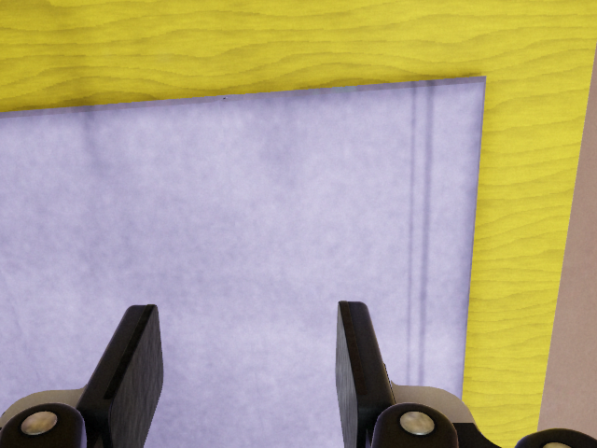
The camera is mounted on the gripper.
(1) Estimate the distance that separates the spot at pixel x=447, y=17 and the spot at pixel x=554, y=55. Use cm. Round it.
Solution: 3
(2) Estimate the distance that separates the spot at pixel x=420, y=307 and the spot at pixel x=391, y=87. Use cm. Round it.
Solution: 7
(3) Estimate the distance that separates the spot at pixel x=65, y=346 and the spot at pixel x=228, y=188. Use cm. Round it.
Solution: 8
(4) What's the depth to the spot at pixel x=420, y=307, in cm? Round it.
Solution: 18
